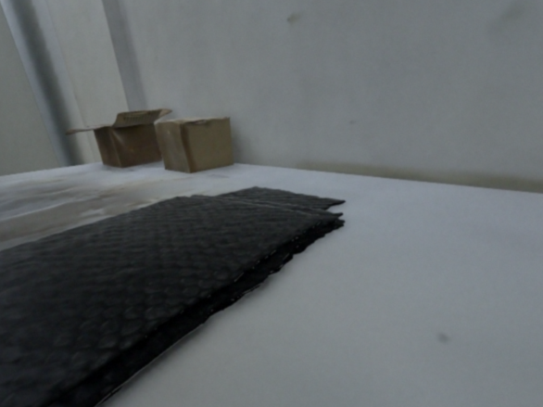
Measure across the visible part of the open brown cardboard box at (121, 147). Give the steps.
Physical size ≈ 13.9 cm
Edges: (117, 113), (124, 167)
Apparent size = √((124 - 117)² + (167 - 113)²) = 54 px
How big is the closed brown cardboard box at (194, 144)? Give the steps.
Physical size ≈ 16.1 cm
Edges: (159, 147), (231, 142)
Apparent size = √((231 - 159)² + (147 - 142)²) = 72 px
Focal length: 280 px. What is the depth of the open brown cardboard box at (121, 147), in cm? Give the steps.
Distance from the camera = focal length · physical size / apparent size = 280 · 13.9 / 54 = 72.1 cm
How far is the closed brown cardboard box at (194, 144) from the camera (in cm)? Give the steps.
Distance from the camera = focal length · physical size / apparent size = 280 · 16.1 / 72 = 62.6 cm
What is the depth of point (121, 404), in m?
0.114
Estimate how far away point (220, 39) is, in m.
0.600
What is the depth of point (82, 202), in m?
0.427
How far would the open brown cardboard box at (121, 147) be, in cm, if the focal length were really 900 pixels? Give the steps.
Distance from the camera = focal length · physical size / apparent size = 900 · 13.9 / 54 = 231.7 cm
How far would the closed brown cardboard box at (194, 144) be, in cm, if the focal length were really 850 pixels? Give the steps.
Distance from the camera = focal length · physical size / apparent size = 850 · 16.1 / 72 = 190.1 cm
